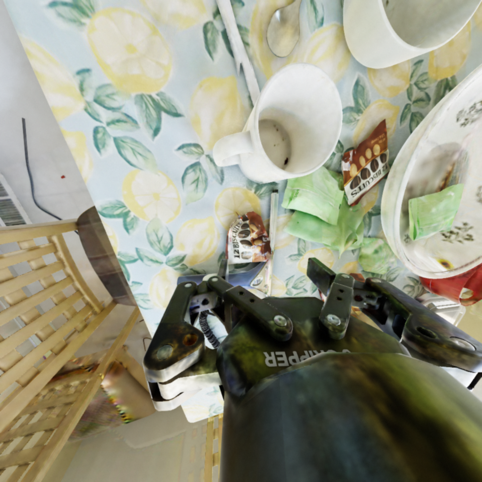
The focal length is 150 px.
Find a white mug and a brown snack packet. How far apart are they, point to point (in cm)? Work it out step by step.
White mug: at (283, 130), depth ≈ 20.5 cm
Brown snack packet: at (251, 242), depth ≈ 22.2 cm
Offset across the image ≈ 16.3 cm
Depth offset = 22.2 - 20.5 = 1.7 cm
Straight-line distance = √(offset across the image² + depth offset²) = √(16.3² + 1.7²) = 16.4 cm
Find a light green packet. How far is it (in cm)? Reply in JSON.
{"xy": [303, 194], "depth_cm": 22.3}
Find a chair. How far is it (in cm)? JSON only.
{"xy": [114, 275], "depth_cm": 52.3}
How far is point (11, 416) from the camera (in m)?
0.29
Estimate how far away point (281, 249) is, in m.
0.27
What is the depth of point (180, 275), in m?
0.25
